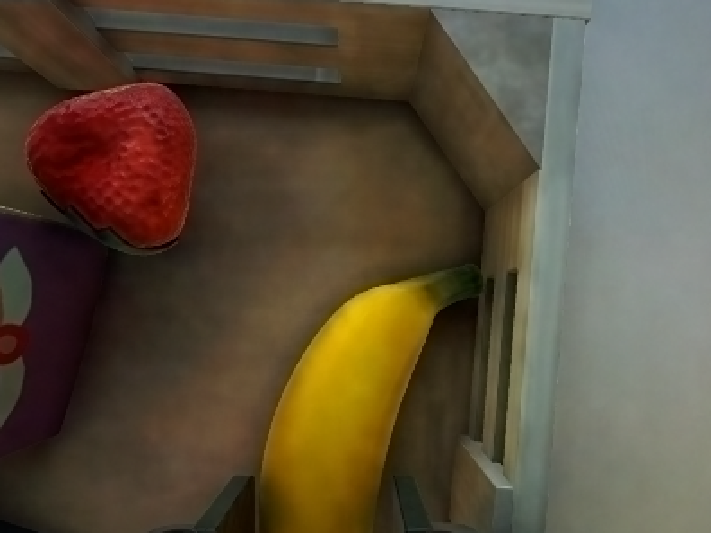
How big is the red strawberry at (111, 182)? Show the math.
Real span: about 4.3 cm
Edges: (111, 88), (111, 247)
Span in pixels = 247 - 88 = 159 px
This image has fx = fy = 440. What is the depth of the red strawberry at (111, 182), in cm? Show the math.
Distance = focal length * real span / span in pixels = 440 * 4.3 / 159 = 11.9 cm
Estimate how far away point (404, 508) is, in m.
0.11
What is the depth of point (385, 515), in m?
0.16
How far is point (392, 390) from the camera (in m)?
0.12
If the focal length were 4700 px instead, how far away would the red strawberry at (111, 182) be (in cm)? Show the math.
Distance = focal length * real span / span in pixels = 4700 * 4.3 / 159 = 127.1 cm
